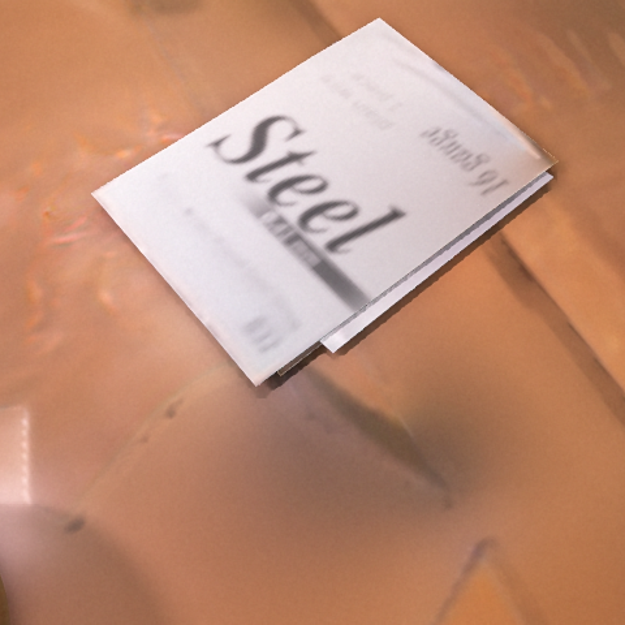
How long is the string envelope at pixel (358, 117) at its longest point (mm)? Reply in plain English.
Looks like 145 millimeters.
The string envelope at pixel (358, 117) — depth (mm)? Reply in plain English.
235 millimeters from the camera.
